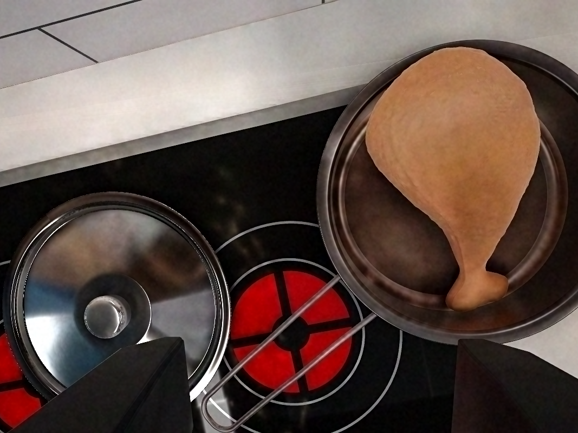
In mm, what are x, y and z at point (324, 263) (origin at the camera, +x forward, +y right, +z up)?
(164, 14, -19)

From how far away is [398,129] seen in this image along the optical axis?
11.2 cm

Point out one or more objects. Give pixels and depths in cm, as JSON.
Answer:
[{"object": "toy chicken drumstick", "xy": [450, 151], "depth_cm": 10.7}]

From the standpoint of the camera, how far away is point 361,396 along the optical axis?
6.49 inches

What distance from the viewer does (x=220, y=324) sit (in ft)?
0.540

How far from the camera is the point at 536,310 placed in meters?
0.133

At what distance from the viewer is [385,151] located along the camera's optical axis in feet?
0.381

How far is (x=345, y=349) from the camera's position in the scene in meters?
0.164

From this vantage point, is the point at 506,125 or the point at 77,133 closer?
the point at 506,125

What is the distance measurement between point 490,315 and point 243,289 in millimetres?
94

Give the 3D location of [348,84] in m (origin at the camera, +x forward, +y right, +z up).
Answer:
(0.164, 0.024, 0.054)

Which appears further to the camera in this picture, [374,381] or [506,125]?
[374,381]

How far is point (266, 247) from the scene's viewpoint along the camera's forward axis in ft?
0.544

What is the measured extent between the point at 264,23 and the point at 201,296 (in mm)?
116

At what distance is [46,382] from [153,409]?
14.6 centimetres

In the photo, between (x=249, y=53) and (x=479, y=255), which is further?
(x=249, y=53)

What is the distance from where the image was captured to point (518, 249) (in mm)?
155
